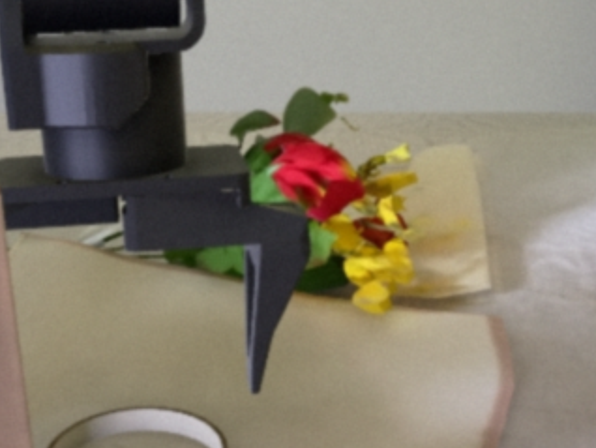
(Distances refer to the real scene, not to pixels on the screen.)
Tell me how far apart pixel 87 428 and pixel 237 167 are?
0.503ft

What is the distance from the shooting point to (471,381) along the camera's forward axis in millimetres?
525

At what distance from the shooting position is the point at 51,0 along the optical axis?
37.4 centimetres

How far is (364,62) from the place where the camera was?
2.031m

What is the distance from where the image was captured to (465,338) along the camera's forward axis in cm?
57.2

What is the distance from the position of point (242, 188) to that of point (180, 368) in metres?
0.173

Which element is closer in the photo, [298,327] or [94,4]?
[94,4]

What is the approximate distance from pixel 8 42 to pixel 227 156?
3.92 inches

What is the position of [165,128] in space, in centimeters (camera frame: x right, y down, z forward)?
(-5.0, -3.6, 39.5)

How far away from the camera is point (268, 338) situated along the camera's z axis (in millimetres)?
422

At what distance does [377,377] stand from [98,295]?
168 mm

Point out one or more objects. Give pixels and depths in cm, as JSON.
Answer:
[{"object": "white tape roll", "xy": [100, 424], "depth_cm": 47.4}]

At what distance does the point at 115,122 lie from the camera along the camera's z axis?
0.376m

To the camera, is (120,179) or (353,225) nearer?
(120,179)

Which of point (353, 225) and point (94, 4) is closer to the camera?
point (94, 4)

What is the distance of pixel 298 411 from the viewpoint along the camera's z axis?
19.67 inches

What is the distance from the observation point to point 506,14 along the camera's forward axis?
1.969 metres

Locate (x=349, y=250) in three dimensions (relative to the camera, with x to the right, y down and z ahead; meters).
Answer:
(0.029, 0.015, 0.594)
